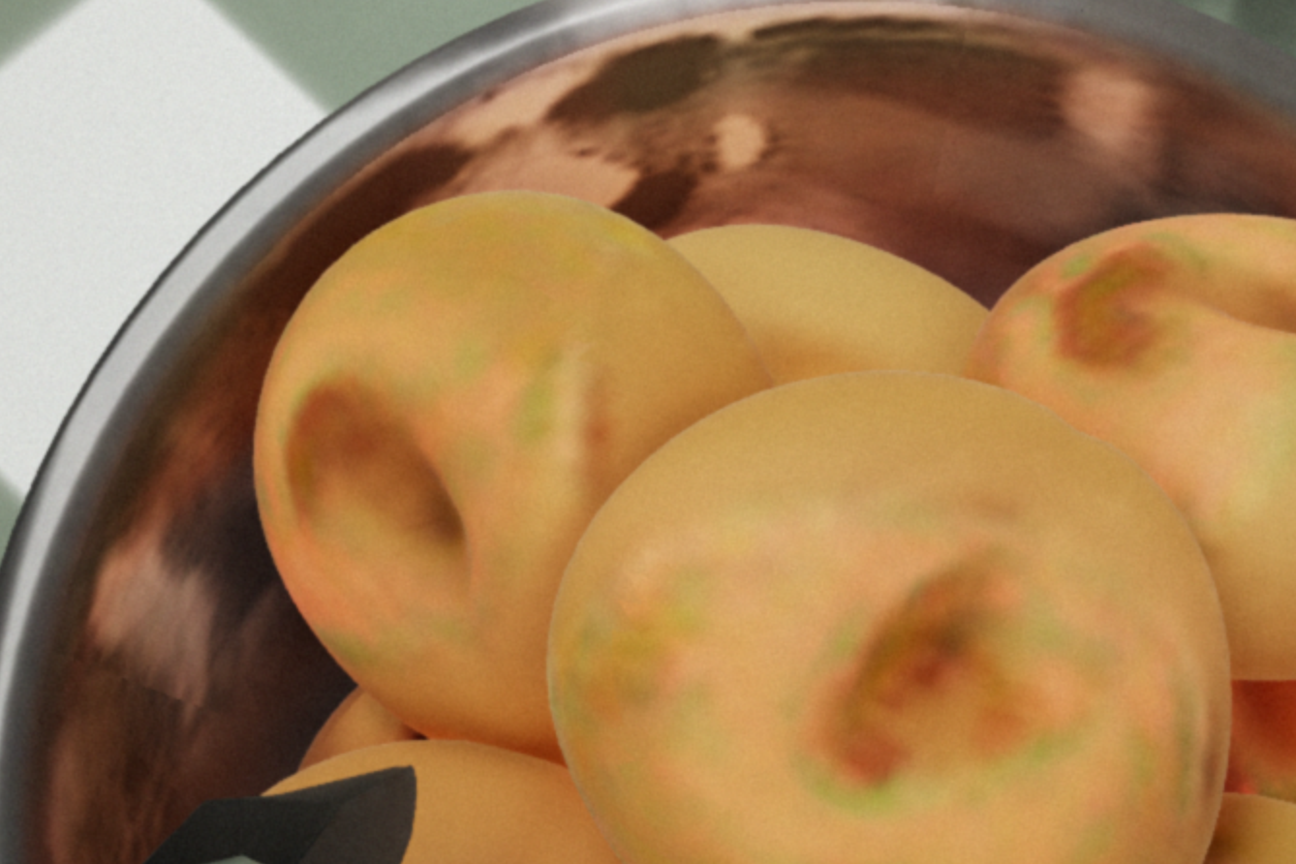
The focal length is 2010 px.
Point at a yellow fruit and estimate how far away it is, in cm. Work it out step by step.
Position in the image: (826, 682)
Edges: (546, 676), (1230, 676)
Size in the image = 1230 - 546 = 684 px
Physical size ≈ 8.8 cm
Depth = focal length · physical size / size in the image = 2010 · 8.8 / 684 = 25.9 cm
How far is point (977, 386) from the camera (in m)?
0.272
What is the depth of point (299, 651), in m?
0.359
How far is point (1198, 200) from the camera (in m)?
0.360
